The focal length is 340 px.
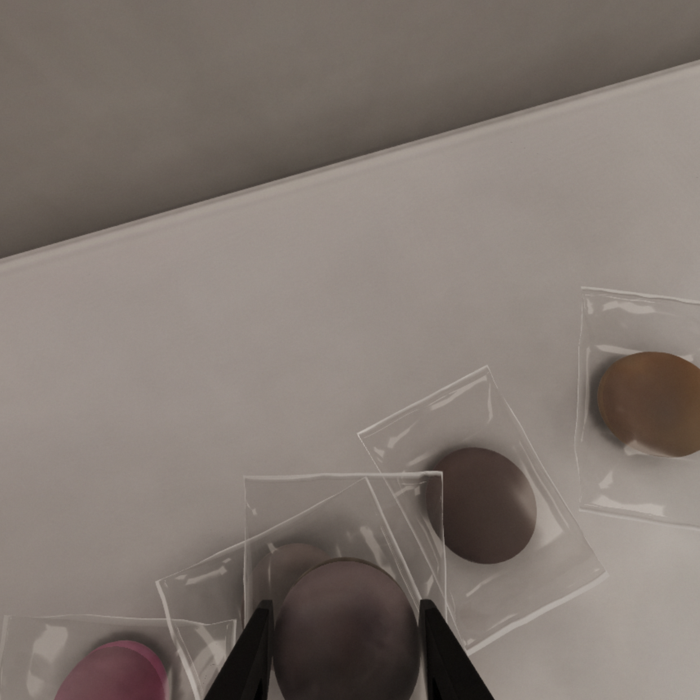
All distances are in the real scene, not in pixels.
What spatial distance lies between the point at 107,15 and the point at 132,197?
0.256ft

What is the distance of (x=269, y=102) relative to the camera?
0.12m

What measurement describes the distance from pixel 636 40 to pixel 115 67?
209 millimetres

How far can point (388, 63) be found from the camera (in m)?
0.12

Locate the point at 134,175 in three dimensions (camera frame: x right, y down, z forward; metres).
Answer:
(-0.091, -0.075, 0.135)

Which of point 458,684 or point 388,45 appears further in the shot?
point 388,45

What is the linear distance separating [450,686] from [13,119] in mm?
193

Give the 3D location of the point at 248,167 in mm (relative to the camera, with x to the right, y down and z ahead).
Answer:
(-48, -87, 151)

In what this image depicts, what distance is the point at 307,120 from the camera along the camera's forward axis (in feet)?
0.44

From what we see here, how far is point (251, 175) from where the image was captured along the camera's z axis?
0.512ft

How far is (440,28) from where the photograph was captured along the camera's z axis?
111mm

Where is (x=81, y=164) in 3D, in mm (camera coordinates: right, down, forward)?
(-104, -73, 123)

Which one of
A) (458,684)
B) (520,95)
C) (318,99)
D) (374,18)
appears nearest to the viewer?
(458,684)

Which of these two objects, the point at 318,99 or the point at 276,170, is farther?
the point at 276,170

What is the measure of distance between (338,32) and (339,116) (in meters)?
0.03

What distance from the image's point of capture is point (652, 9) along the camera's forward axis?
13.0 centimetres

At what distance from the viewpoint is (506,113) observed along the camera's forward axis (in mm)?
166

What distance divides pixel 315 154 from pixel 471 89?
7.5 cm

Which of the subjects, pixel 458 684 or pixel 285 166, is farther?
pixel 285 166

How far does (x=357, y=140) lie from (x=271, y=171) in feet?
0.14

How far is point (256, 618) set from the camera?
0.09 meters

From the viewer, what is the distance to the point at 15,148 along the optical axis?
10.9 centimetres

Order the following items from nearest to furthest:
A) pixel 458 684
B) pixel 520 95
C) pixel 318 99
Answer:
1. pixel 458 684
2. pixel 318 99
3. pixel 520 95
